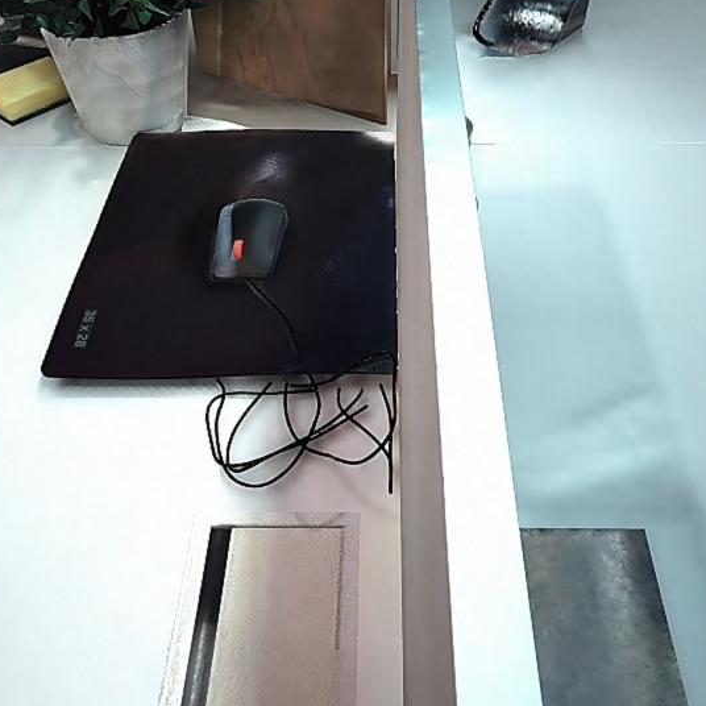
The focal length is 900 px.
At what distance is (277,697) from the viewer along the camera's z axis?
549mm

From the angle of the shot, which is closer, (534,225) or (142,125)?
(534,225)

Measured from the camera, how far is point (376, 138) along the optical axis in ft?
3.192

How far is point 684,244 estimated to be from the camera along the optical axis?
861 millimetres

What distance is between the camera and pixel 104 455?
0.690m

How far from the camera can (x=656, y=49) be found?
115.9cm

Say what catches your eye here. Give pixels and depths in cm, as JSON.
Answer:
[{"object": "sponge", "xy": [44, 95], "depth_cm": 106.2}, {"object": "mouse", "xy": [262, 232], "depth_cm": 81.4}]

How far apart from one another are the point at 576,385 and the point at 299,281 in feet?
0.830

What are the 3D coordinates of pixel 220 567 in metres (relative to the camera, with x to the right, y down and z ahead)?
(-0.090, 0.145, 0.619)

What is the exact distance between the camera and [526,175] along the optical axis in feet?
3.125

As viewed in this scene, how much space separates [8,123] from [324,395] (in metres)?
0.585

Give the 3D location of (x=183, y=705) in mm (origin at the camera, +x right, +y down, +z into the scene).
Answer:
(-102, 212, 550)

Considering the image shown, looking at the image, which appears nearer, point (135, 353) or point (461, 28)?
point (135, 353)

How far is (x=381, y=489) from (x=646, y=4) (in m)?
0.930

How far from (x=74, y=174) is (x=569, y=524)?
2.127 ft

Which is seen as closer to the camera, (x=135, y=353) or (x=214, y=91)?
(x=135, y=353)

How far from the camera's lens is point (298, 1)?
99.3cm

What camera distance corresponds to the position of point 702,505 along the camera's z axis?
25.30 inches
